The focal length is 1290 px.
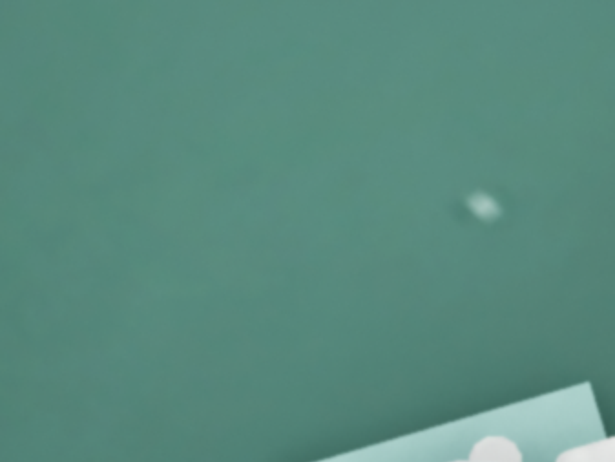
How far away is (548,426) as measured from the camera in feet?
0.525

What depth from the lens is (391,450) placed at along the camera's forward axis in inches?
6.38

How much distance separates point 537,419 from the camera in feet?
0.526

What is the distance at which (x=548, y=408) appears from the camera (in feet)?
0.526

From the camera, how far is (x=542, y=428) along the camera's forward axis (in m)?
0.160

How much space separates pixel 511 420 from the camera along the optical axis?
0.161 meters
